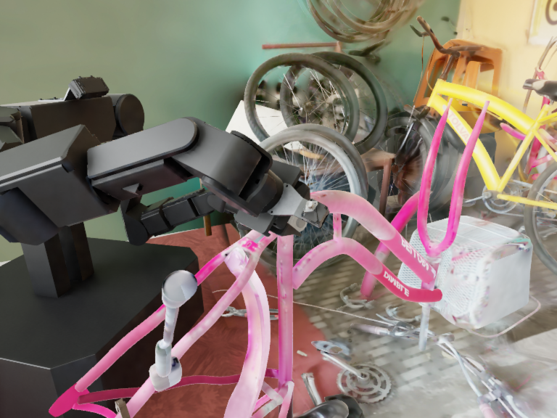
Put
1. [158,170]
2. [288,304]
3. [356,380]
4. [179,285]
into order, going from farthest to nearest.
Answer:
[356,380], [288,304], [158,170], [179,285]

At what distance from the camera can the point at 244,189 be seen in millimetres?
506

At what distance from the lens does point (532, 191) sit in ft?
5.166

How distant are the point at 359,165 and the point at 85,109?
1.149 meters

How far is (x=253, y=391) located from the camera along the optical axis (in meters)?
0.716

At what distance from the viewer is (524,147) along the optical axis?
159.5 cm

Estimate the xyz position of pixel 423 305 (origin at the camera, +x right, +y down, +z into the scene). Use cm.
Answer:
(36.8, 24.5, 102.7)

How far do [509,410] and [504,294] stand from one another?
0.896ft

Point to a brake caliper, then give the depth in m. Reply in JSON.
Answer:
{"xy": [345, 300], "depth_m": 1.443}

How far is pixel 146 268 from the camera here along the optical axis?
1.244m

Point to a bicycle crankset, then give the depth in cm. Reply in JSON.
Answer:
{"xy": [362, 382], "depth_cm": 106.3}

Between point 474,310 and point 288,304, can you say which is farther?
point 474,310

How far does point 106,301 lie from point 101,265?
0.237m

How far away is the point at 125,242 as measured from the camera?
4.740 ft

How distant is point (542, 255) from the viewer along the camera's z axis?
5.080 ft

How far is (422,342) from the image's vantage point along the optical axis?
1.062 m

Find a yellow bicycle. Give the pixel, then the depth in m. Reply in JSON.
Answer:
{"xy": [464, 94], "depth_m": 1.772}

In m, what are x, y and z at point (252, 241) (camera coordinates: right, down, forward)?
(-0.041, 0.050, 0.623)

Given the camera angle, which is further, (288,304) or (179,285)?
(288,304)

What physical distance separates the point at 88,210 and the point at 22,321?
0.681 meters
